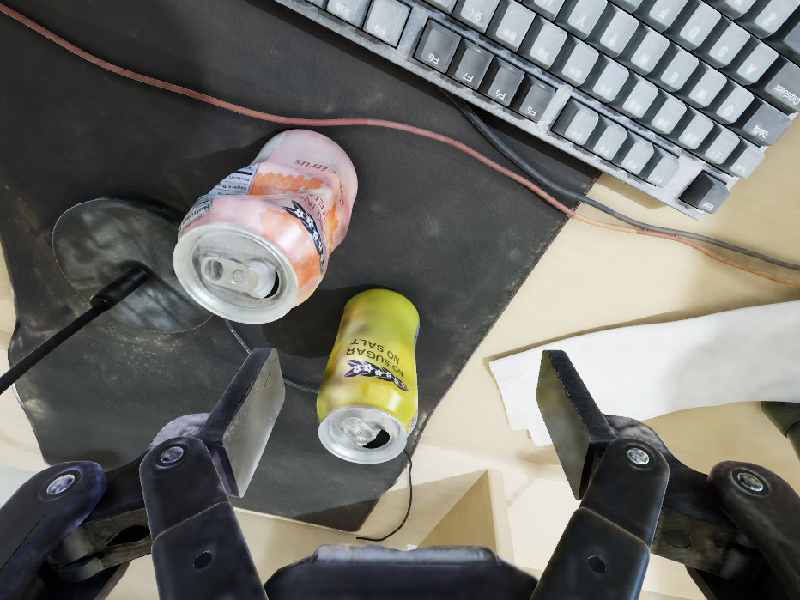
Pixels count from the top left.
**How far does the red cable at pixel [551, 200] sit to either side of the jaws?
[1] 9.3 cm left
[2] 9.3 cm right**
[2] 9.3 cm right

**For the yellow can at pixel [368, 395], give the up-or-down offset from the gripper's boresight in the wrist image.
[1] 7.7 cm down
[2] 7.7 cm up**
[1] 7.7 cm down

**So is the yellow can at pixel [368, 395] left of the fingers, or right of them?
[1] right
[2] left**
[2] left

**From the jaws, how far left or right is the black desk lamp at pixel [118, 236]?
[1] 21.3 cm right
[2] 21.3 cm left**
[2] 21.3 cm left

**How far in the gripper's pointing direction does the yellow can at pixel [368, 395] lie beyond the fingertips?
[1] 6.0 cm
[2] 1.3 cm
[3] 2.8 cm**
[1] 6.0 cm

